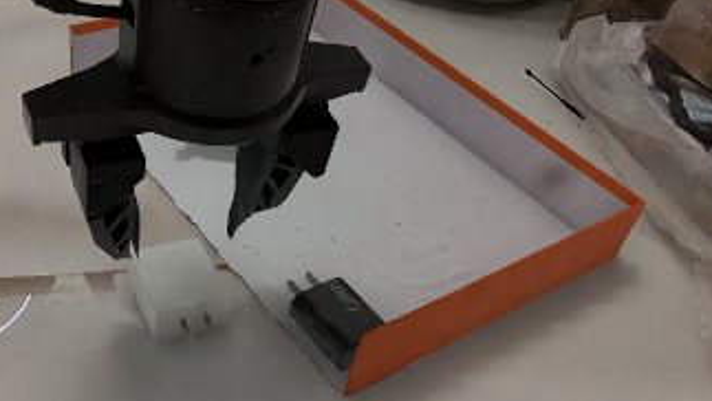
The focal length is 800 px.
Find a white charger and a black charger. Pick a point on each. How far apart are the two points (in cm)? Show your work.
White charger: at (162, 272), depth ~ 41.9 cm
Black charger: at (336, 327), depth ~ 40.3 cm
Difference across the image ~ 9.3 cm
Depth difference = 41.9 - 40.3 = 1.6 cm
Total distance = sqrt(difference across the image**2 + depth difference**2) = sqrt(9.3**2 + 1.6**2) = 9.4 cm
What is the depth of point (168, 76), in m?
0.293
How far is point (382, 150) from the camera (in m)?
0.556
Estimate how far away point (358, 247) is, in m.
0.480
